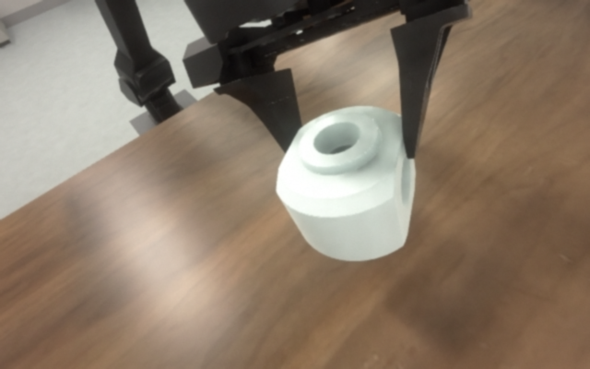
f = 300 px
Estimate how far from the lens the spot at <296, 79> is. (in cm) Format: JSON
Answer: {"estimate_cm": 47.3}
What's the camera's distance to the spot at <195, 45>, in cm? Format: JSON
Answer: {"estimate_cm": 19.0}
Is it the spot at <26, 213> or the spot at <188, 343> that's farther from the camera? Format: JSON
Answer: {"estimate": "spot at <26, 213>"}
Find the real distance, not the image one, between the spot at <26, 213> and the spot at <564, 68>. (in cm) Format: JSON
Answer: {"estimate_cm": 74.3}
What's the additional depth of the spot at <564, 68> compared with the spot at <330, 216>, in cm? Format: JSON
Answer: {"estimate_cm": 24.0}
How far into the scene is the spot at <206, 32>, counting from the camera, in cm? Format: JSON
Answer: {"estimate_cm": 12.0}
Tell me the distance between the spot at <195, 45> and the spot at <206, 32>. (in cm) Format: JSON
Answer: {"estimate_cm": 7.9}
